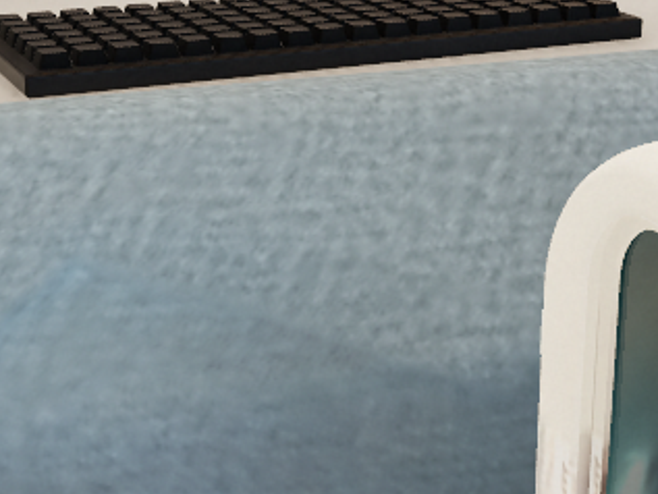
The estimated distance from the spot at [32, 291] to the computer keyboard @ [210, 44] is 18 in.
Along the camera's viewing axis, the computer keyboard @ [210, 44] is 35 in out.
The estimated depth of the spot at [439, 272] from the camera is 18 in.
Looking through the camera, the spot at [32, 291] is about 17 in away.
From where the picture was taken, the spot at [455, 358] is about 18 in away.
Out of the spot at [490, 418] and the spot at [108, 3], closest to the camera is the spot at [490, 418].
